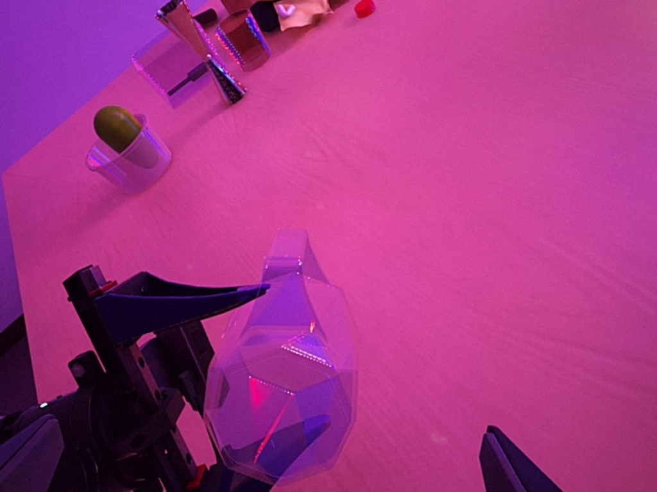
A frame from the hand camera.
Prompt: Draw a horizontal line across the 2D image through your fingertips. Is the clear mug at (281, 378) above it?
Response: Yes.

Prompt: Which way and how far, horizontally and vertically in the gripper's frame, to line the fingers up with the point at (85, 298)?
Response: Left: 10.7 cm, then down: 4.5 cm.

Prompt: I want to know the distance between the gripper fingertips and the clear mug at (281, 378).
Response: 9.7 cm.

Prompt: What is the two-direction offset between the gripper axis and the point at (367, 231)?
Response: Right: 5.4 cm, then down: 10.4 cm.

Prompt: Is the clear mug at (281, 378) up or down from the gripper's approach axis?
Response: Down.

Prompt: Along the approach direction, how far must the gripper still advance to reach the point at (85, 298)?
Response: 13.5 cm.

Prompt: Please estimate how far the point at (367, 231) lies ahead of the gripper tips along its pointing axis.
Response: 36.1 cm.

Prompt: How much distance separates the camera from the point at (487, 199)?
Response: 43.4 cm.

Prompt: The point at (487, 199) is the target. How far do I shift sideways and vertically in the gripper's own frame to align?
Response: Right: 15.6 cm, then down: 6.2 cm.

